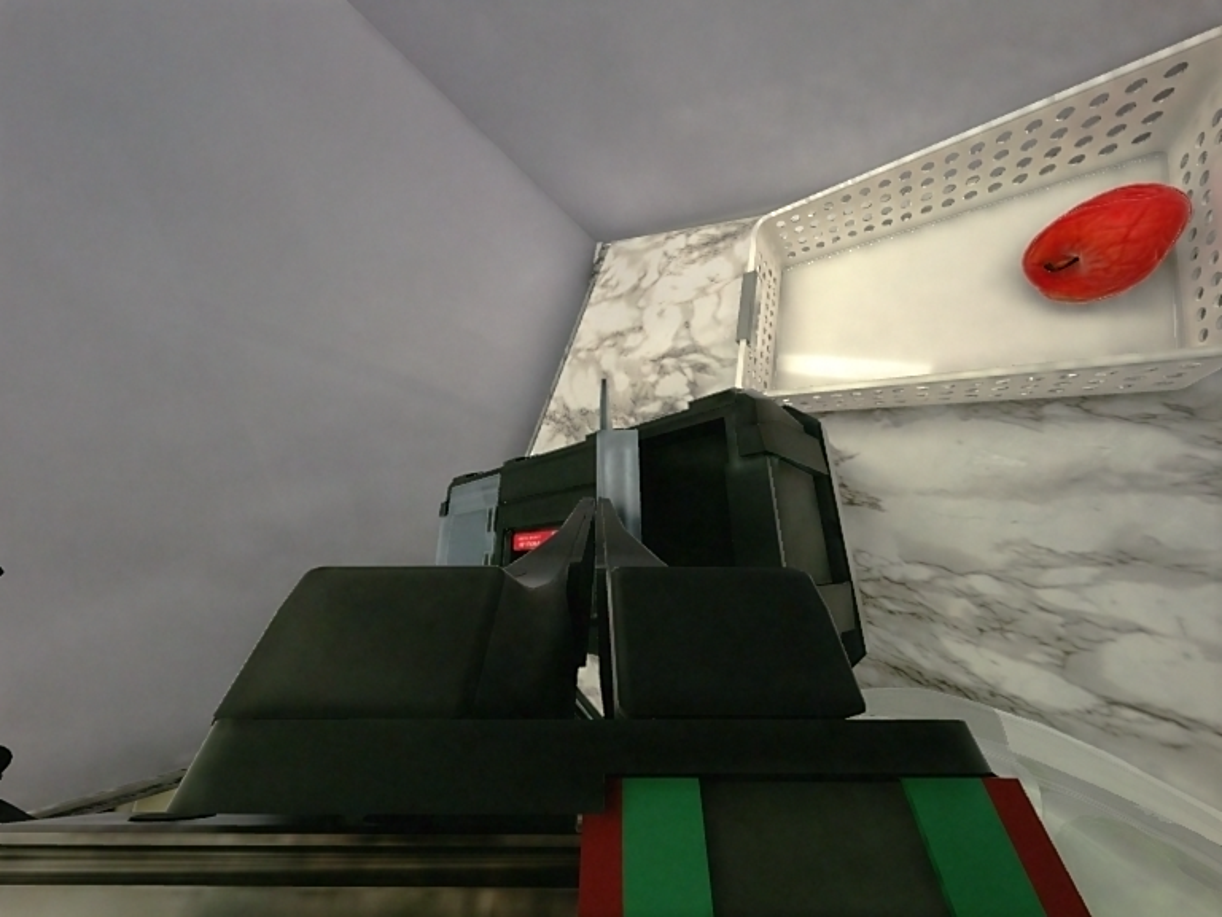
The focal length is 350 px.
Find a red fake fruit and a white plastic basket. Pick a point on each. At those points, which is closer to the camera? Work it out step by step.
Red fake fruit: at (1132, 230), depth ≈ 22.3 cm
White plastic basket: at (965, 282), depth ≈ 32.4 cm
Compare the depths: 22.3 < 32.4
Answer: red fake fruit
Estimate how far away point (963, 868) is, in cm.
2.2
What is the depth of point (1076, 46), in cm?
24.8
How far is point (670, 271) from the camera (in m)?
0.569
